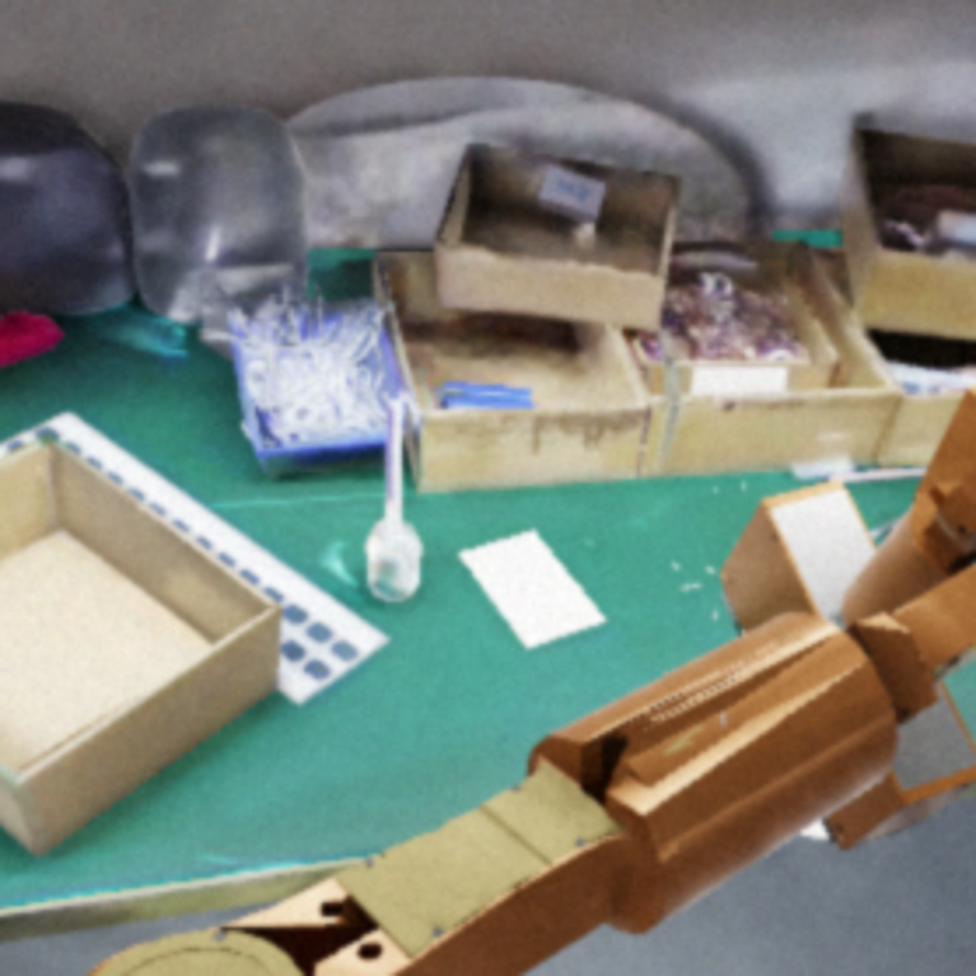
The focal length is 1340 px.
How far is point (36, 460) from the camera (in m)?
0.837
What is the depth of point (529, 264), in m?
1.007
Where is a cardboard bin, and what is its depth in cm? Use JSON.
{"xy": [757, 446], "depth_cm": 102.0}
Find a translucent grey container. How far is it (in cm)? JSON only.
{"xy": [208, 169], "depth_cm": 97.4}
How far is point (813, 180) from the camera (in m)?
1.280
